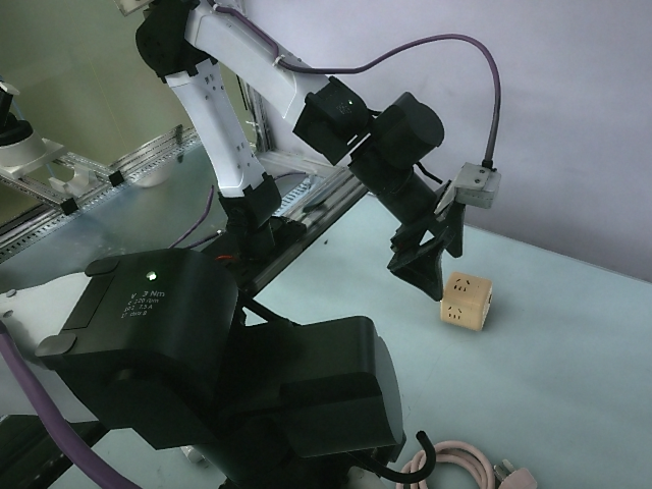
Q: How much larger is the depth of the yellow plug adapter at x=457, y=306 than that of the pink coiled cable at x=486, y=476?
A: Looks like 14.7 cm.
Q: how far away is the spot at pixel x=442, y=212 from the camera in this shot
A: 58.8 cm, roughly.
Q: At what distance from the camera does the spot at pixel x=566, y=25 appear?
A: 66.6 cm or so.
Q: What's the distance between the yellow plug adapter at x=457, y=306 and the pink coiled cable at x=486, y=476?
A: 22.0 cm or so.
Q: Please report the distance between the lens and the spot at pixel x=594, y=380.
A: Somewhere near 62.0 cm.
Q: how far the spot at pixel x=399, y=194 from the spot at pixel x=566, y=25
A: roughly 33.1 cm
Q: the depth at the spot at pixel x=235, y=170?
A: I'd estimate 73.9 cm.
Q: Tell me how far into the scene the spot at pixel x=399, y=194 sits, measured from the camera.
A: 60.6 cm from the camera.
